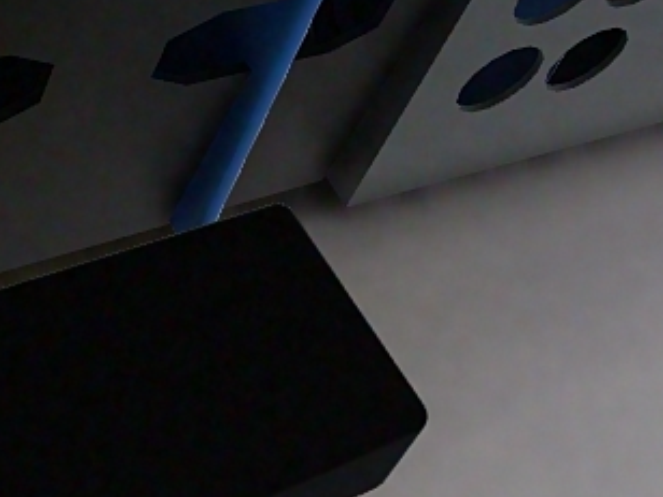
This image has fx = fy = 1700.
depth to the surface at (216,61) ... 0.351 m
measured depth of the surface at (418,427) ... 0.265 m
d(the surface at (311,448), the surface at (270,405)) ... 0.009 m
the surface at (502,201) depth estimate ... 0.431 m
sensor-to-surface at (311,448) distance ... 0.254 m
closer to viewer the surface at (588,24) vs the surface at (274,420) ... the surface at (274,420)
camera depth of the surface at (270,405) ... 0.256 m
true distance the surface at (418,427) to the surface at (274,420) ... 0.024 m
